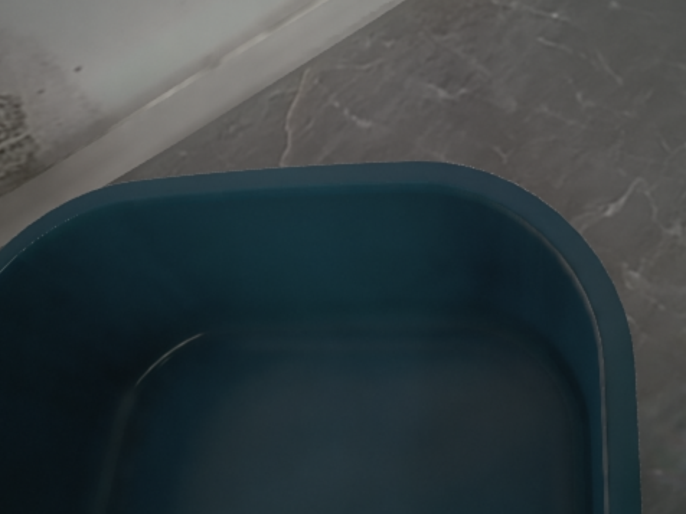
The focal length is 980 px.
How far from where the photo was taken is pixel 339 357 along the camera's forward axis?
0.276m

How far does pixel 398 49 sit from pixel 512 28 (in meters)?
0.037

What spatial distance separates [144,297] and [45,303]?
0.094ft

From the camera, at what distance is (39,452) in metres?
0.262

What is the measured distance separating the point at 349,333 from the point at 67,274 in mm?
78

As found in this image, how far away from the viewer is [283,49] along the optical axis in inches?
14.15

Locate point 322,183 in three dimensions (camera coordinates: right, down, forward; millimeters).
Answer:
(-5, -17, 224)

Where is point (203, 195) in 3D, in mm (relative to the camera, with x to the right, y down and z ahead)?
(-33, -15, 234)

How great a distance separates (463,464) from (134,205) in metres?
0.106

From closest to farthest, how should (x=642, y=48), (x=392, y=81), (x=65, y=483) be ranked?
1. (x=65, y=483)
2. (x=642, y=48)
3. (x=392, y=81)

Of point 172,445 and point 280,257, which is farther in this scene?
point 172,445

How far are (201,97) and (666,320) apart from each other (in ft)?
0.621

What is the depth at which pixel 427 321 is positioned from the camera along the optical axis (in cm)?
27.0

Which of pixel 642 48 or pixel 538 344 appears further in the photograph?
pixel 642 48

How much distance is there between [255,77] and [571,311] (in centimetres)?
18.2

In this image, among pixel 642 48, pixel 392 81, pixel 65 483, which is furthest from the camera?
pixel 392 81

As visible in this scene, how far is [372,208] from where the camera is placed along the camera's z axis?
22.9 centimetres

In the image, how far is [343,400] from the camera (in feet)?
0.887

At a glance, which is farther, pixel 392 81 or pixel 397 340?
pixel 392 81

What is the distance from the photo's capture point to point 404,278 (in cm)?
25.6

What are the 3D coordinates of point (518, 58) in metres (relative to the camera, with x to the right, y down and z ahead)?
(0.055, -0.062, 0.305)

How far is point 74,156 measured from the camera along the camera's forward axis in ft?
1.211

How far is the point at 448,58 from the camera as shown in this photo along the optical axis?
313 millimetres
